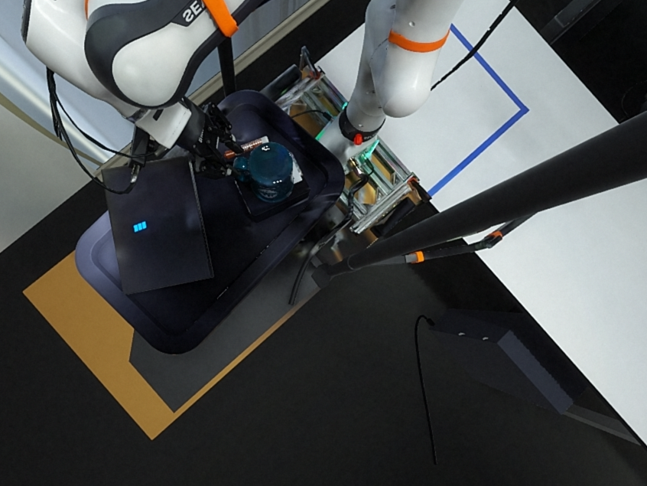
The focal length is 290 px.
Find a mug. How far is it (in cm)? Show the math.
Pixel: (264, 164)
Opposite edges: (253, 148), (283, 200)
Size in the image = √((283 − 253)² + (200 − 148)²) = 60 px
Real size ≈ 13.1 cm
Depth = focal length × real size ÷ size in the image = 290 × 13.1 ÷ 60 = 63.3 cm
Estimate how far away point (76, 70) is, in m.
0.352
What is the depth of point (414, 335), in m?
1.746
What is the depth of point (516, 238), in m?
1.024
